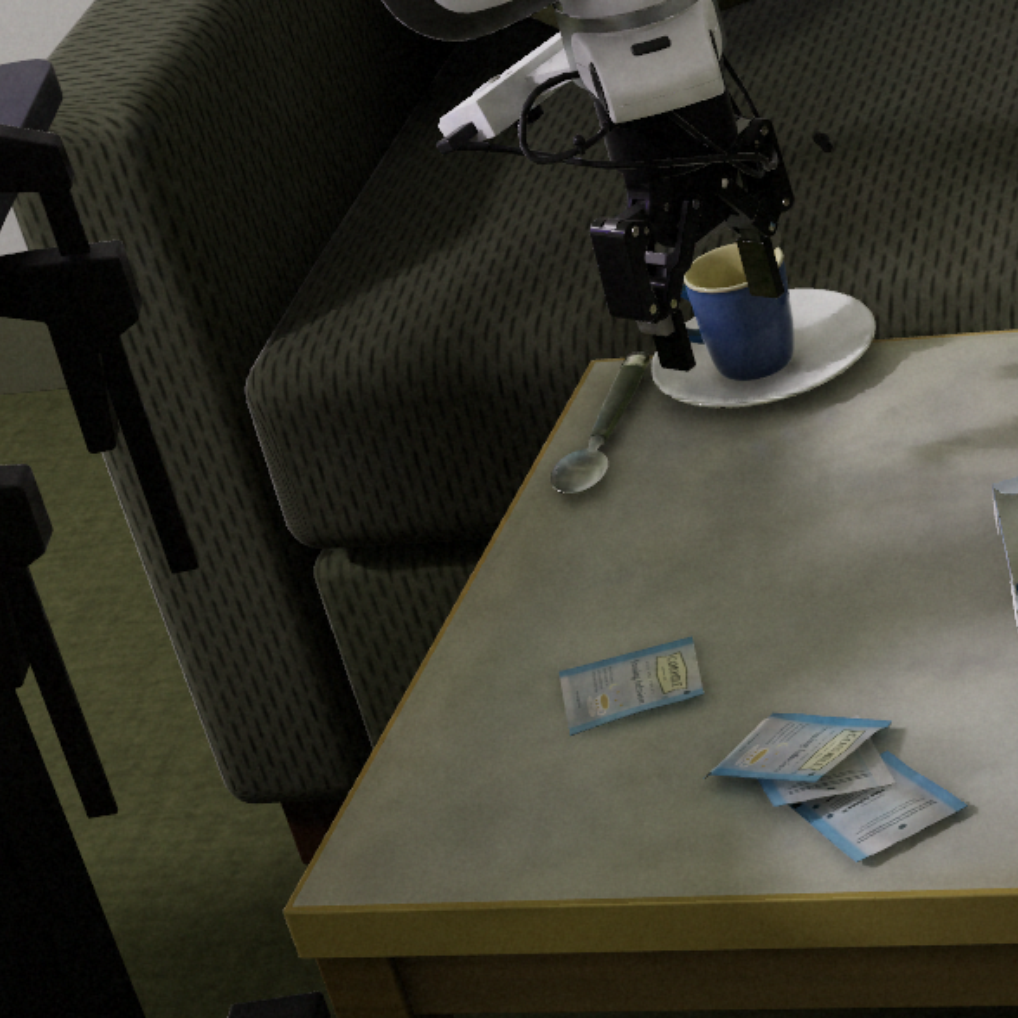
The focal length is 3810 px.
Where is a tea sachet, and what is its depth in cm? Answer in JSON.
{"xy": [785, 759], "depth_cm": 196.9}
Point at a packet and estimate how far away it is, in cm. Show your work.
Position in the image: (646, 688)
Edges: (564, 703), (698, 668)
Apparent span = √((698 - 564)² + (703 - 668)²) = 138 px
Actual span ≈ 7.5 cm
Depth = focal length · actual span / apparent span = 3810 · 7.5 / 138 = 207.1 cm
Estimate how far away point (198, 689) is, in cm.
274.1
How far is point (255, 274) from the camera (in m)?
2.620
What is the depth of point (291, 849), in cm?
286.4
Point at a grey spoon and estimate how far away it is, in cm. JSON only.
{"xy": [579, 466], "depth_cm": 229.0}
